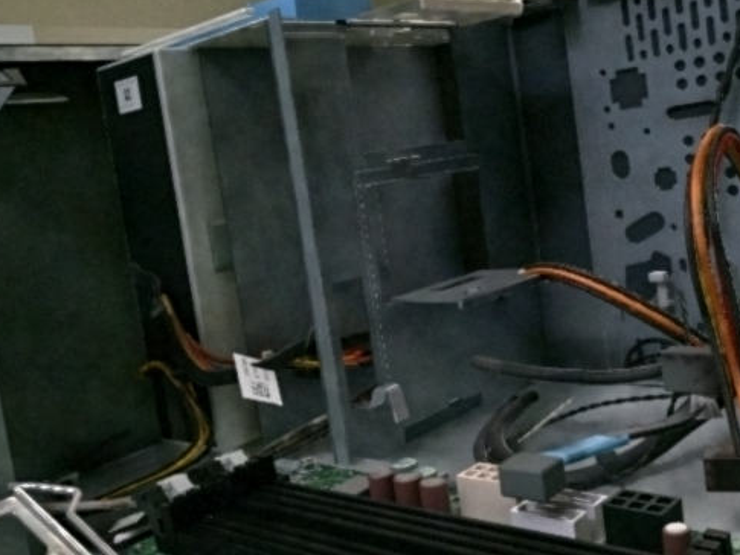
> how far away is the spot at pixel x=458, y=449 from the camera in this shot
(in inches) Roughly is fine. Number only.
13
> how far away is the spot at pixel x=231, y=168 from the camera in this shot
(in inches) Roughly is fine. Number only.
13
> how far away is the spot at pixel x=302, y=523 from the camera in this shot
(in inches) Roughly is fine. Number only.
9
